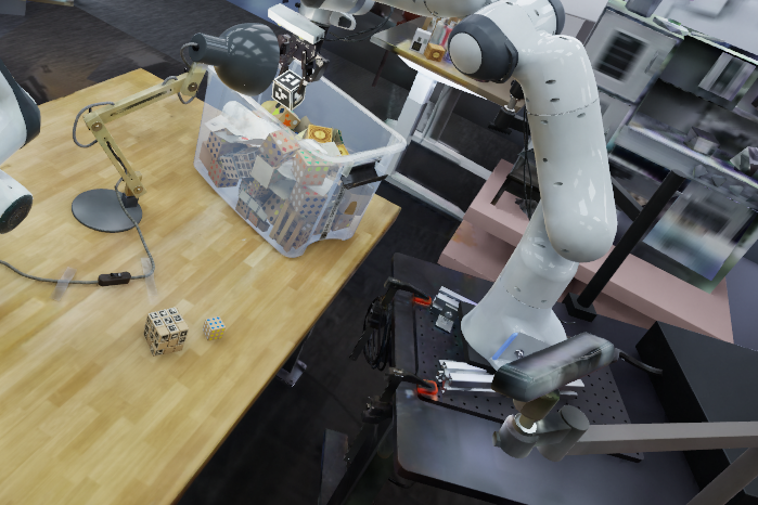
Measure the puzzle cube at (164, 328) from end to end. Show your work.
Actual size ≈ 7.9 cm
Edge pixels: (160, 309), (171, 353)
Size in pixels = √((171 − 160)² + (353 − 309)²) = 45 px
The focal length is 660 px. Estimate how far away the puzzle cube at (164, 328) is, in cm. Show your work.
Depth = focal length × actual size ÷ size in pixels = 660 × 7.9 ÷ 45 = 115.9 cm
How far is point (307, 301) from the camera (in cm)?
140.0
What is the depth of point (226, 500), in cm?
177.5
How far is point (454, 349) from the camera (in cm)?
134.8
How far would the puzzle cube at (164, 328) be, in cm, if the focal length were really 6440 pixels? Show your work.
Depth = focal length × actual size ÷ size in pixels = 6440 × 7.9 ÷ 45 = 1130.6 cm
